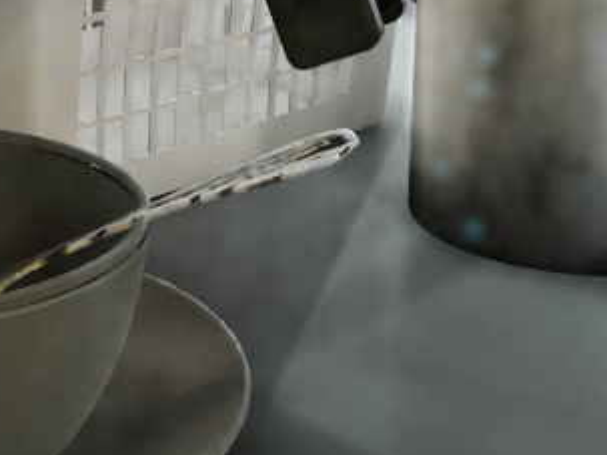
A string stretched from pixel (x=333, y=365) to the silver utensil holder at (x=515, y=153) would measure 114 mm.
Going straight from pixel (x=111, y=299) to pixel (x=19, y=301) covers 32 mm.
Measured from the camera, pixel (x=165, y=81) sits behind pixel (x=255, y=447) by 344 mm.
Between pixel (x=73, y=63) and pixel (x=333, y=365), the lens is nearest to pixel (x=333, y=365).
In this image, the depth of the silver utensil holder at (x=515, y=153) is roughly 536 mm.
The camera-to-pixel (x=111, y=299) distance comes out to 357 mm.
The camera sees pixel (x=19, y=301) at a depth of 329 mm.
